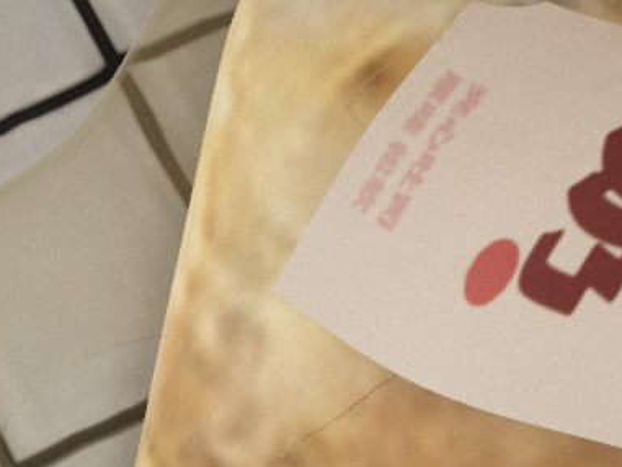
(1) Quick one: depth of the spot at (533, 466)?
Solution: 37.1cm
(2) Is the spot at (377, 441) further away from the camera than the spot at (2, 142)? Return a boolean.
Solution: false
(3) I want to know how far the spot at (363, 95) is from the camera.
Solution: 38.7cm
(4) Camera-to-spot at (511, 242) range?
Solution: 36.5cm
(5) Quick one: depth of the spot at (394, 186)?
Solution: 37.1cm
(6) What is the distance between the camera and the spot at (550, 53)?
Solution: 38.0cm
